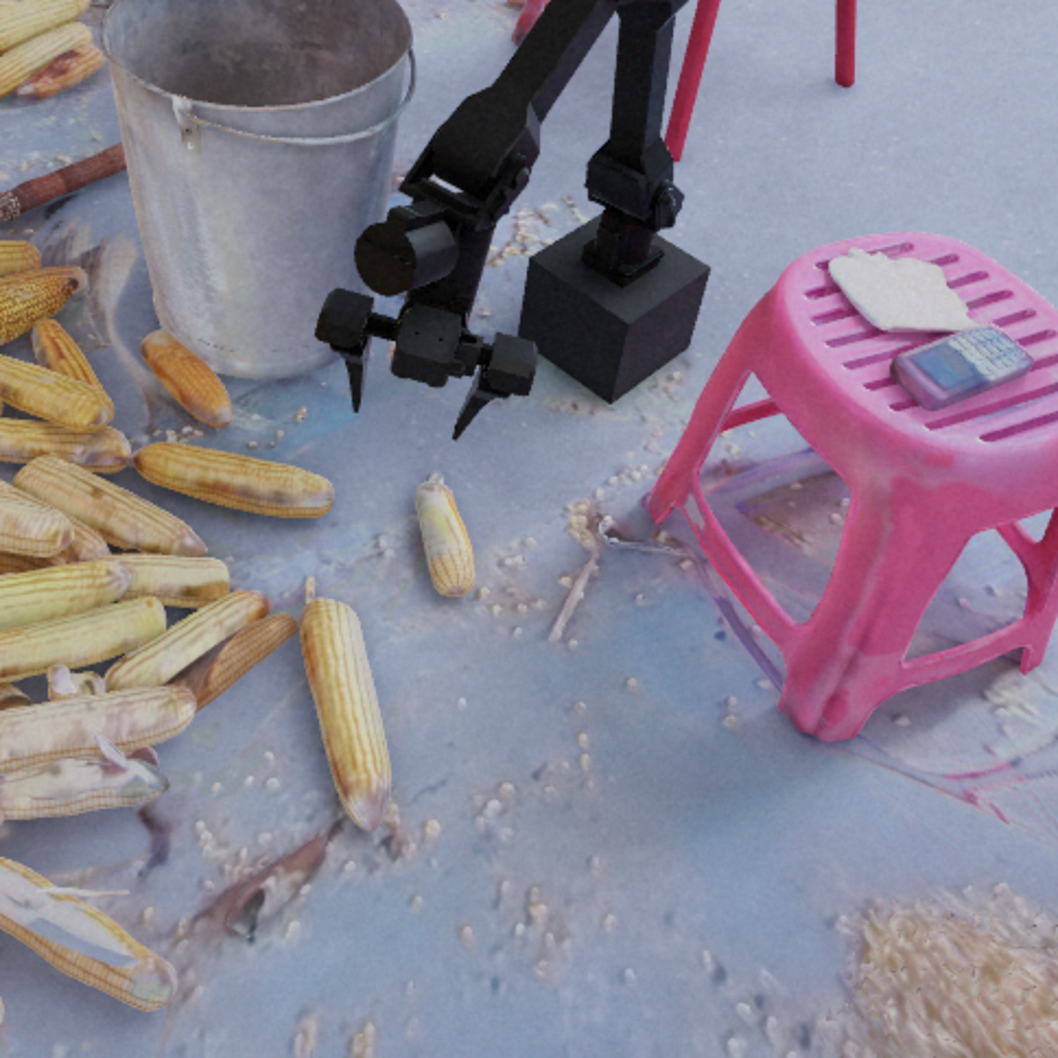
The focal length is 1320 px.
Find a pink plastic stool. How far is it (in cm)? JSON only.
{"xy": [862, 632], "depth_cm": 107.7}
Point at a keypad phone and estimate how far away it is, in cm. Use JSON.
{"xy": [941, 363], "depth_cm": 103.2}
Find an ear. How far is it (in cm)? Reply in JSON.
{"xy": [455, 575], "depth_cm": 122.2}
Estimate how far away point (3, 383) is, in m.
1.346
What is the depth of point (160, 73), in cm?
142.6
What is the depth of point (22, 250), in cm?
151.1
